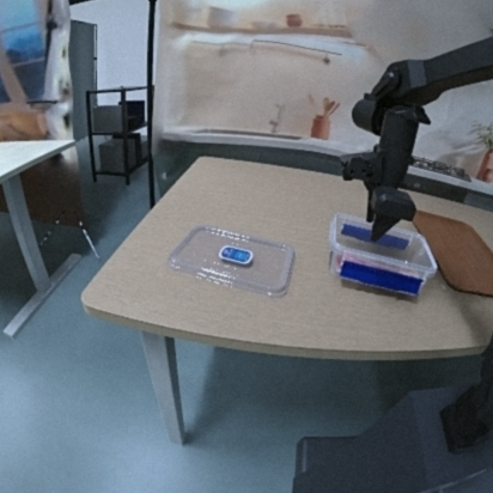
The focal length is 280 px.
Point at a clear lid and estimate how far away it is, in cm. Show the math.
Position in the image: (201, 244)
Edge pixels: (179, 243), (291, 274)
Size in pixels = sqrt((291 - 179)^2 + (274 - 243)^2) = 116 px
True size ≈ 20.5 cm
Distance = focal length * true size / size in pixels = 280 * 20.5 / 116 = 49.5 cm
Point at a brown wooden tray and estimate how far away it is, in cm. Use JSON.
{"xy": [473, 271], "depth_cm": 46.7}
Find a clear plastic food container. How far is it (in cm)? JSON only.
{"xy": [406, 257], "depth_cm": 50.1}
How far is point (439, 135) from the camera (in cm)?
77.4
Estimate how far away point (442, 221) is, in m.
0.686
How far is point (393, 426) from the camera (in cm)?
26.1
